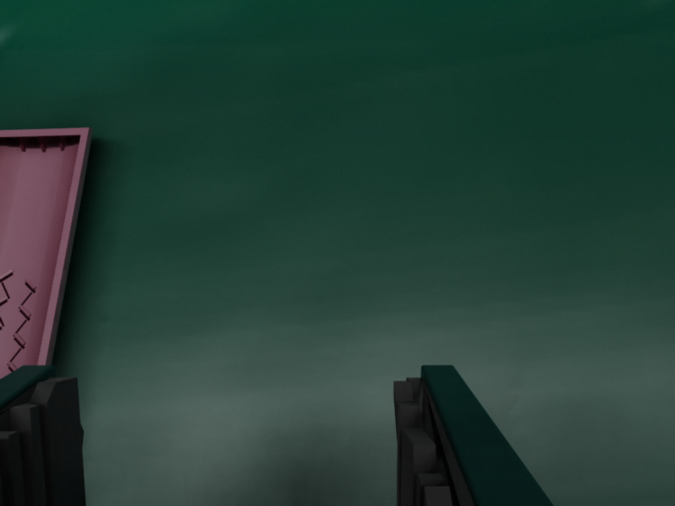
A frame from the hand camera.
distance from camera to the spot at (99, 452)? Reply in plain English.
Seen from the camera, the spot at (99, 452) lies at a depth of 5.0 inches.
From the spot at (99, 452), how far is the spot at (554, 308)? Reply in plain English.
The 3D distance between the spot at (99, 452) and the spot at (554, 308) comes to 4.0 inches.
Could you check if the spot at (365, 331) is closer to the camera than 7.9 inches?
yes
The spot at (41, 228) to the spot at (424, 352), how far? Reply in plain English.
From the spot at (41, 228) to the spot at (424, 352) it is 3.6 inches.
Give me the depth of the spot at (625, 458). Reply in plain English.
From the look of it, the spot at (625, 458) is 4.8 inches from the camera.
